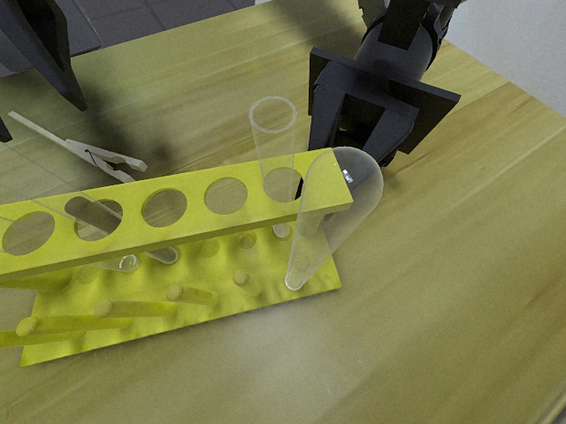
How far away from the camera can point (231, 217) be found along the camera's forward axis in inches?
4.29

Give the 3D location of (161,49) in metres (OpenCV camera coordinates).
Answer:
(-0.177, -0.236, 0.311)

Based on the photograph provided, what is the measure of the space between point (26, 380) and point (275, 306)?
0.184 meters

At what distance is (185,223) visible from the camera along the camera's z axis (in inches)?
4.22

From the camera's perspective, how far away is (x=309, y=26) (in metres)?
0.343

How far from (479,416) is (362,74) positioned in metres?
0.250

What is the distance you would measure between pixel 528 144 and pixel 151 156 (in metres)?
0.431

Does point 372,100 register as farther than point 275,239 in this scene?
No

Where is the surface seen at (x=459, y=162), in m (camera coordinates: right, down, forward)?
(0.196, -0.054, 0.238)

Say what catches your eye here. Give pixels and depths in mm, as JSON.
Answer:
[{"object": "empty glass test tube", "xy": [328, 205], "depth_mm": 36}, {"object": "wooden test tube holder", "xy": [81, 150], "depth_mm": 223}]

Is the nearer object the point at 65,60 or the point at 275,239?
the point at 65,60

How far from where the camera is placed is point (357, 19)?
353mm

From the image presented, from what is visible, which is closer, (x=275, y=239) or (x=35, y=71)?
(x=275, y=239)

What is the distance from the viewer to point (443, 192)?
222 millimetres

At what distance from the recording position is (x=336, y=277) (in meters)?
0.173

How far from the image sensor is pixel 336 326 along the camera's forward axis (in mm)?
170

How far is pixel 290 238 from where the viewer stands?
18.6cm

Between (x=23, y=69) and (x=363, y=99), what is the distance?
61.8 centimetres
